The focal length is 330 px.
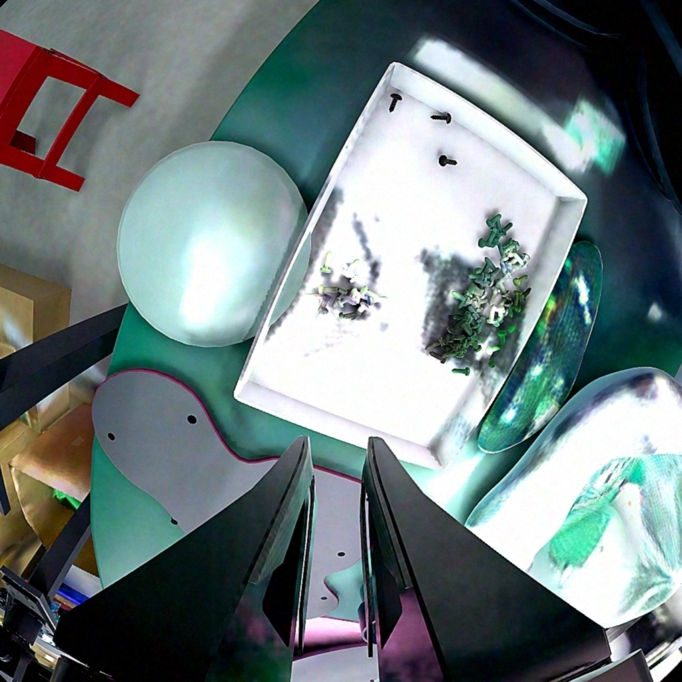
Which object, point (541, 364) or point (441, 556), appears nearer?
point (441, 556)

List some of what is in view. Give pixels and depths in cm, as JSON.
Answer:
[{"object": "red stool", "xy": [54, 172], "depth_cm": 58.7}, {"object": "screws", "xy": [448, 350], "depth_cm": 15.2}, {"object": "pale rounded disc", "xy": [202, 256], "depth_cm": 12.0}]

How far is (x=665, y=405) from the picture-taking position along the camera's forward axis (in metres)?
0.121

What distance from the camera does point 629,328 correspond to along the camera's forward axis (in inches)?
6.57

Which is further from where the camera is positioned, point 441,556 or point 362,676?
point 362,676

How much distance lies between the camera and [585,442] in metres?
0.140

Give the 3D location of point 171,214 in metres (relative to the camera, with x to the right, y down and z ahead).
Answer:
(-0.069, -0.052, 0.115)

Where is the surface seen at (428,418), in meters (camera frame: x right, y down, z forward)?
(0.047, 0.041, 0.168)

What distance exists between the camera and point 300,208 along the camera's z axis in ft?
0.416

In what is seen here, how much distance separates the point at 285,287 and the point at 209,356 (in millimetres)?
54

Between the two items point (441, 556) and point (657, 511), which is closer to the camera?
point (441, 556)

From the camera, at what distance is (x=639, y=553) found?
0.170 metres

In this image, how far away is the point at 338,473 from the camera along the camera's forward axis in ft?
0.562

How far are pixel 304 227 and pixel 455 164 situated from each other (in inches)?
3.01

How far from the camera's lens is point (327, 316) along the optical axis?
148 millimetres

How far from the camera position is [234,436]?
166 mm

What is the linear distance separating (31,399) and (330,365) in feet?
1.043

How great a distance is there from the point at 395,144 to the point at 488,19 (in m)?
0.110
